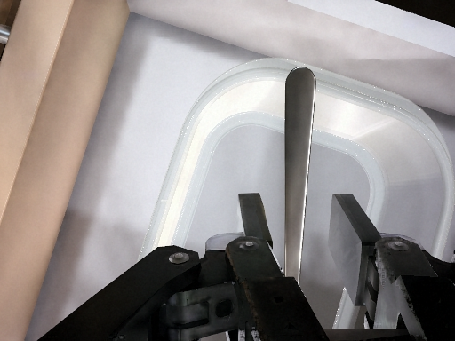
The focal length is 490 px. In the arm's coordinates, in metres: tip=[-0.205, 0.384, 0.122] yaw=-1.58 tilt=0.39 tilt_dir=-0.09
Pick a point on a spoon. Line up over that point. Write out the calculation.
Spoon: pixel (295, 215)
Spot straight below the gripper: (257, 207)
Error right in the image ≈ 0.013 m
Error up in the image ≈ -0.002 m
Image right, in the arm's axes = (cos(yaw), sin(yaw)) = (cos(-1.58), sin(-1.58)) = (-0.009, -1.000)
Image up, in the arm's axes = (-sin(yaw), cos(yaw)) = (1.000, -0.009)
Move = error right × image right + error up × image up = 0.013 × (-0.009, -1.000) + (-0.002) × (1.000, -0.009) = (-0.002, -0.013) m
New position = tip + move = (-0.205, 0.384) + (-0.002, -0.013) = (-0.207, 0.371) m
Distance to move = √((-0.002)² + (-0.013)²) = 0.013 m
Lined up to begin with (within 0.02 m)? 0.013 < 0.02, so yes
